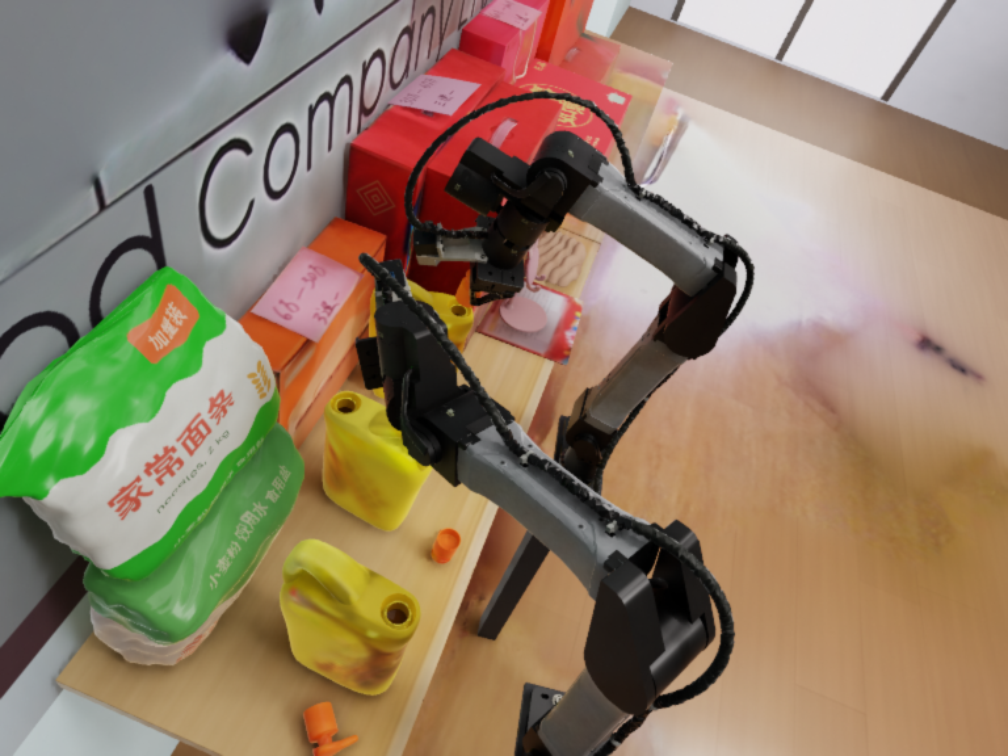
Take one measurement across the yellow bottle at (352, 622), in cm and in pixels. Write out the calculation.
Physical size ≈ 14.7 cm
Endpoints: (281, 588), (405, 649)
Size in the image = √((405 - 281)² + (649 - 588)²) = 138 px
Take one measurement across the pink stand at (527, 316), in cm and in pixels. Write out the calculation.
Physical size ≈ 9.5 cm
Endpoints: (501, 303), (544, 325)
Size in the image = √((544 - 501)² + (325 - 303)²) = 48 px
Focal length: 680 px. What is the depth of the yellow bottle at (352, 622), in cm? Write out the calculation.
Distance from the camera = focal length · physical size / size in the image = 680 · 14.7 / 138 = 72.4 cm
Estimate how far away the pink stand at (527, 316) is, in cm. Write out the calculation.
Distance from the camera = focal length · physical size / size in the image = 680 · 9.5 / 48 = 134.6 cm
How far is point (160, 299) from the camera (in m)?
0.65
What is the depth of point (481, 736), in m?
1.49
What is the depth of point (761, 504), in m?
2.10
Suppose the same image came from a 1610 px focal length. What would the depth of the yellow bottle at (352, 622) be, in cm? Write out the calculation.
Distance from the camera = focal length · physical size / size in the image = 1610 · 14.7 / 138 = 171.5 cm
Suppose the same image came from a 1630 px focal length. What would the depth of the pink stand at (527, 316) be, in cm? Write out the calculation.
Distance from the camera = focal length · physical size / size in the image = 1630 · 9.5 / 48 = 322.6 cm
